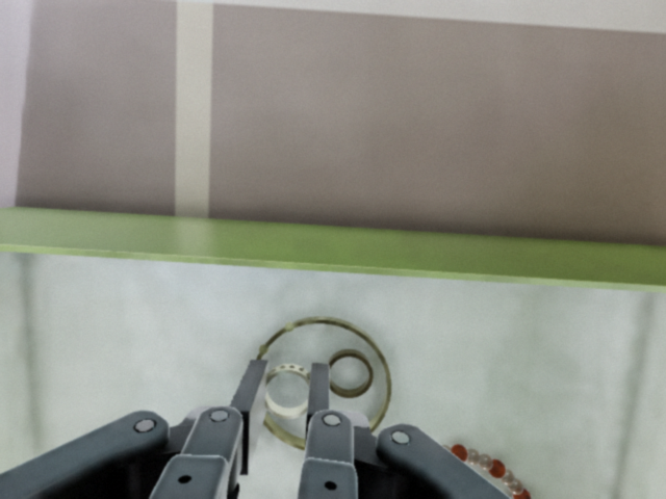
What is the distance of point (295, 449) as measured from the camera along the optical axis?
180 millimetres

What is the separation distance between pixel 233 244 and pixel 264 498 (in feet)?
0.45

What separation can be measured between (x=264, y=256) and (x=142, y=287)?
3.78 inches

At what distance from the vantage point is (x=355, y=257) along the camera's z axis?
0.346 feet

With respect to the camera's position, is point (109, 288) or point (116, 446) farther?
point (109, 288)

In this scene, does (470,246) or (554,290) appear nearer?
(470,246)

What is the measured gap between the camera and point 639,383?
169 millimetres

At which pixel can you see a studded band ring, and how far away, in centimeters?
[301,410], 15.5 centimeters

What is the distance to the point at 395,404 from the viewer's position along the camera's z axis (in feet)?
0.58

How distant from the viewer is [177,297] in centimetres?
17.1

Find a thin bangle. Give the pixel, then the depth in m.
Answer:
(373,426), 0.172 m

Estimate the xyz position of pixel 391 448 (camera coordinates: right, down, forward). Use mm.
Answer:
(15, 50, 101)

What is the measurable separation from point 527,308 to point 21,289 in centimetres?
21.1

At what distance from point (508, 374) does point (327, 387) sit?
3.38 inches

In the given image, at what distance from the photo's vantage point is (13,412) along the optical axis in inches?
6.75

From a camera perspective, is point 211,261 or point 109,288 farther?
point 109,288

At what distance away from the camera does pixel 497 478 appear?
17.5 centimetres

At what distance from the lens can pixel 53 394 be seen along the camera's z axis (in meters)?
0.18

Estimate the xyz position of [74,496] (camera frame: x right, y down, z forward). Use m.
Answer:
(-0.055, 0.053, 0.086)
